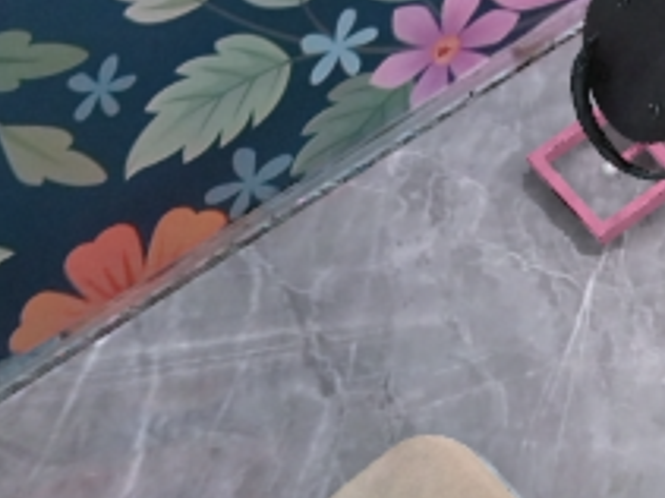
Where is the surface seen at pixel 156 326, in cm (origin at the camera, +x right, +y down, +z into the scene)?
(-6.9, 3.0, 220.1)

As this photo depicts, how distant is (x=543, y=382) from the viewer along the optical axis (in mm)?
2108

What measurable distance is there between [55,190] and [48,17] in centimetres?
8.5

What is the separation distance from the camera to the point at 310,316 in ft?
7.134

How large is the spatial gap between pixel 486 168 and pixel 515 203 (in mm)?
25

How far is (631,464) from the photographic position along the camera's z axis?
206.6 centimetres

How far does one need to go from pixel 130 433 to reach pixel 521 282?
0.163 metres

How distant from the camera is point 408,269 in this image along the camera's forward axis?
7.124 feet

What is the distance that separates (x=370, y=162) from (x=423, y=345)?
158 mm

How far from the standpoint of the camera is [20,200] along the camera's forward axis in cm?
224.5

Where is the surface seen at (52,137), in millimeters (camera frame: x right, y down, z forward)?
(-111, -44, 2233)

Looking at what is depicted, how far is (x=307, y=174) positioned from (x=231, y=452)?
19.4cm

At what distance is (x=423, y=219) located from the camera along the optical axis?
7.172ft

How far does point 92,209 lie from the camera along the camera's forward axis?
2.264 metres

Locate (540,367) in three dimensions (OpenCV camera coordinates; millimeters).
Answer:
(78, 45, 2114)

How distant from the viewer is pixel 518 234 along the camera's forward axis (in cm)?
216.2

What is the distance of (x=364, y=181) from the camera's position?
2.211m
